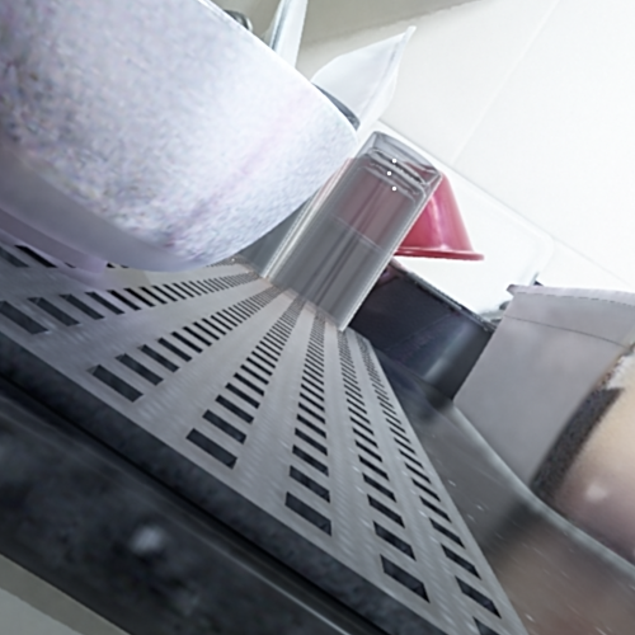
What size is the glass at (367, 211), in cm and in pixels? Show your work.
True span: about 12.5 cm
Edge pixels: (303, 307), (410, 147)
Span in the image = sqrt((410 - 303)^2 + (307 - 147)^2) = 192 px
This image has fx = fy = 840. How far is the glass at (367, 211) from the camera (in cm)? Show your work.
Distance from the camera = focal length * true span / span in the image = 840 * 12.5 / 192 = 54.7 cm
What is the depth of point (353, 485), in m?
0.168
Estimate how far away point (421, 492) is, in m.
0.211
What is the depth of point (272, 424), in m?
0.174
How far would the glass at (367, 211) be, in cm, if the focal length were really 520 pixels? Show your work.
Distance from the camera = focal length * true span / span in the image = 520 * 12.5 / 192 = 33.9 cm
